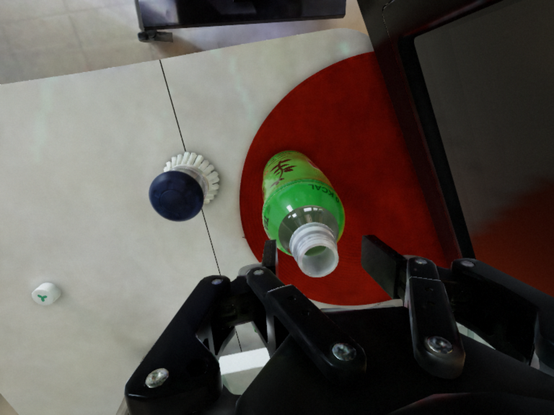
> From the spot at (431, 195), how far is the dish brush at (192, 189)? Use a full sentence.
In the real scene, the spot at (431, 195) and the dish brush at (192, 189) are separated by 28.6 cm, point to point.
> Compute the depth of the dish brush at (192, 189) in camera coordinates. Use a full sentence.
By my estimate, the dish brush at (192, 189) is 28.0 cm from the camera.
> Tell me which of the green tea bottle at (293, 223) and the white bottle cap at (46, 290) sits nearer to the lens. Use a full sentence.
Comparing the green tea bottle at (293, 223) with the white bottle cap at (46, 290), the nearer to the camera is the green tea bottle.
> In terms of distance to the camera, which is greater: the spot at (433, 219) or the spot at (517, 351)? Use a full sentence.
Between the spot at (433, 219) and the spot at (517, 351), the greater distance from the camera belongs to the spot at (433, 219).
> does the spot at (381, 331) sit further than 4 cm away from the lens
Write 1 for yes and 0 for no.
1
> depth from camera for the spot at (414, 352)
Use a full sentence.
The distance from the camera to the spot at (414, 352) is 7.3 cm.
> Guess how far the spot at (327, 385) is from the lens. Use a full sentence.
The image puts the spot at (327, 385) at a depth of 6.7 cm.
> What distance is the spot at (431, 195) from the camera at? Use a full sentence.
In camera coordinates, the spot at (431, 195) has a depth of 33.1 cm.
